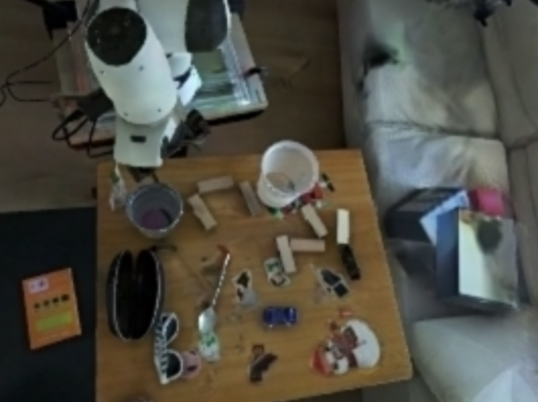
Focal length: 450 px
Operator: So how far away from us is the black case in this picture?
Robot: approximately 0.847 m
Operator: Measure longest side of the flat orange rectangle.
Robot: approximately 0.191 m
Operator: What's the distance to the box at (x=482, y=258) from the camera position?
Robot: approximately 1.535 m
